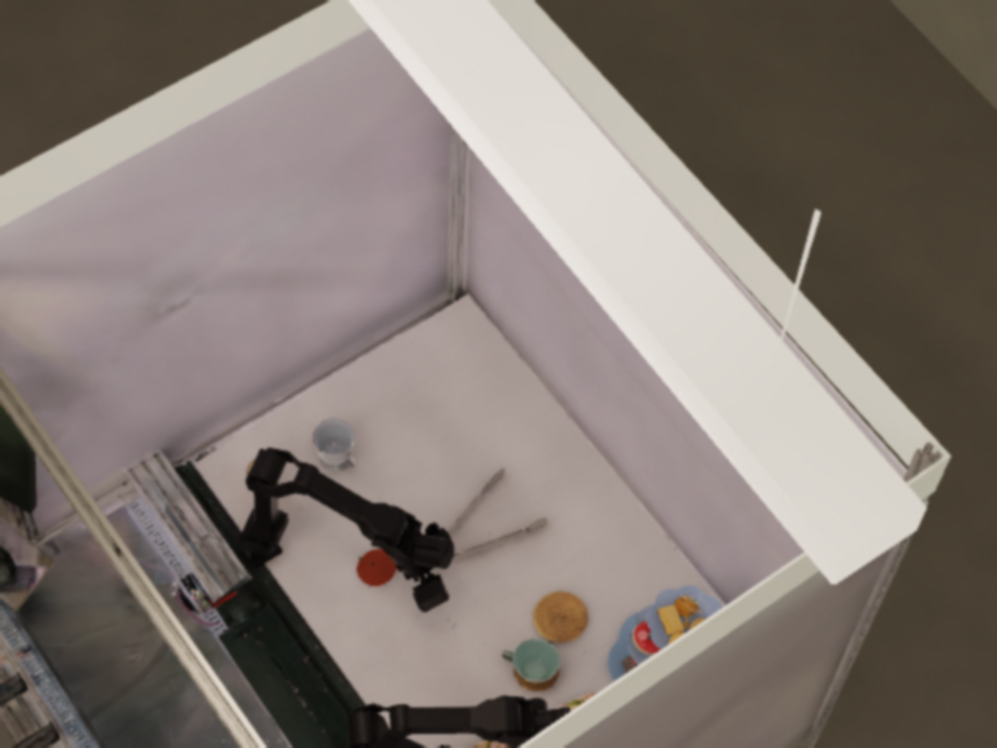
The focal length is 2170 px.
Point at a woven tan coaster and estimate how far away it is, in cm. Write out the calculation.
Position in the image: (563, 625)
Edges: (542, 598), (579, 635)
Size in the image = sqrt((579 - 542)^2 + (635 - 598)^2) = 52 px
Real size ≈ 10.7 cm
Depth = focal length * real size / size in the image = 2170 * 10.7 / 52 = 446.5 cm
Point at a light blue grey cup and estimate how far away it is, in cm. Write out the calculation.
Position in the image: (332, 437)
Edges: (315, 447), (353, 443)
Size in the image = sqrt((353 - 315)^2 + (447 - 443)^2) = 38 px
Real size ≈ 7.8 cm
Depth = focal length * real size / size in the image = 2170 * 7.8 / 38 = 445.4 cm
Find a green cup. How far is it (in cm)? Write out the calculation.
Position in the image: (539, 666)
Edges: (520, 643), (552, 676)
Size in the image = sqrt((552 - 520)^2 + (676 - 643)^2) = 46 px
Real size ≈ 9.1 cm
Depth = focal length * real size / size in the image = 2170 * 9.1 / 46 = 429.3 cm
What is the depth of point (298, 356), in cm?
458.0
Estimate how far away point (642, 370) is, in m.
4.131
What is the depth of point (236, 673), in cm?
426.2
